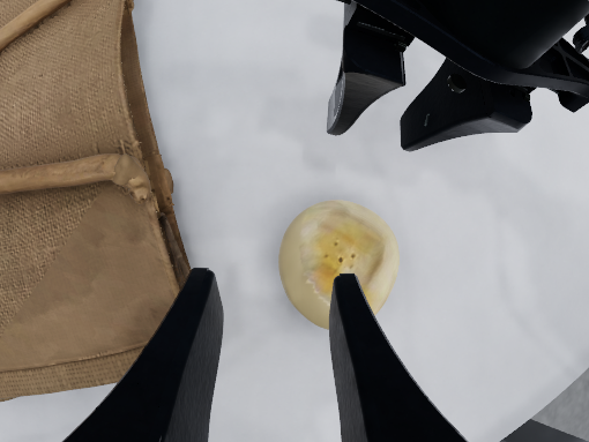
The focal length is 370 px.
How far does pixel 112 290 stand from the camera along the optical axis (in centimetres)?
17.6

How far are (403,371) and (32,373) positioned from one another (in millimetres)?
200

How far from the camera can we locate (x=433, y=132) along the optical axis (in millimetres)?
157

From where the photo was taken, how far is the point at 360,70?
0.108 metres

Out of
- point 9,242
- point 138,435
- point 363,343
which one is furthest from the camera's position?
point 9,242

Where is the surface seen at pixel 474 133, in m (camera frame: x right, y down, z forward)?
(0.078, -0.038, 0.145)

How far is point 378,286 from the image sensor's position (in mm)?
191

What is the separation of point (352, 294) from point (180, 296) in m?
0.043

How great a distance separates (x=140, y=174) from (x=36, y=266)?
0.084 m

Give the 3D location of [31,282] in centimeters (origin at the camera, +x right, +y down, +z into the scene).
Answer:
(-14.4, 3.5, 16.7)

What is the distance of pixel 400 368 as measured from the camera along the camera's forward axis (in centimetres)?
7.0

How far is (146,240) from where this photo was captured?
0.585 feet

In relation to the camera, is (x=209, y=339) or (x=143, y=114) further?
(x=143, y=114)

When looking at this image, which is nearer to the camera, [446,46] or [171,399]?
[171,399]

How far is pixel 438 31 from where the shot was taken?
0.090 meters

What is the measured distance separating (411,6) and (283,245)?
0.473ft

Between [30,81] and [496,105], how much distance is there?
0.248 m

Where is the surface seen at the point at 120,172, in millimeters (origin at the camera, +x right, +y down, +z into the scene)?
(-80, -22, 156)

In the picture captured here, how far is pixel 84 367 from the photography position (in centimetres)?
16.7

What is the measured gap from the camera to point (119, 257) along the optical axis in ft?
0.578

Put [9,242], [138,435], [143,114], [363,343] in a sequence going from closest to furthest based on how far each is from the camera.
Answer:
[138,435] < [363,343] < [9,242] < [143,114]

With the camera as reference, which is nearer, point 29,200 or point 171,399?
point 171,399

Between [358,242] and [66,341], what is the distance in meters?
0.171
